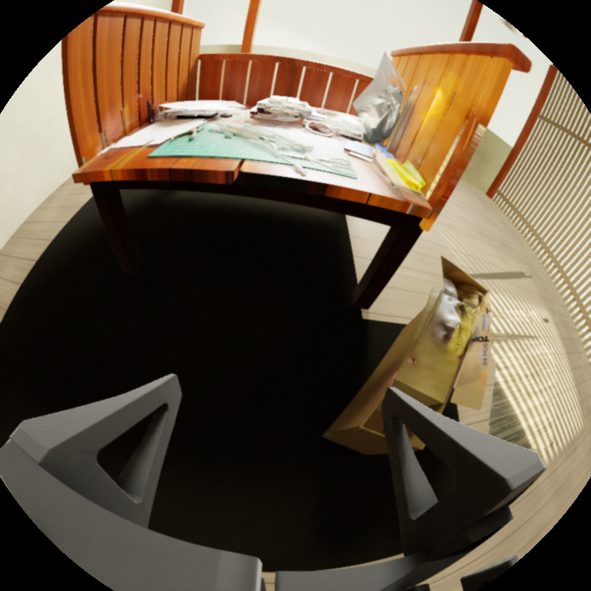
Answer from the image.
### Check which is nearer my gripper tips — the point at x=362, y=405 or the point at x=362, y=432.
The point at x=362, y=432

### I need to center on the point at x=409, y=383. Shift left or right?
Right

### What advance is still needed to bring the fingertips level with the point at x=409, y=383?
Approximately 24.2 cm

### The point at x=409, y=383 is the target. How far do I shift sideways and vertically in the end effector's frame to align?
Right by 22.7 cm, down by 22.4 cm

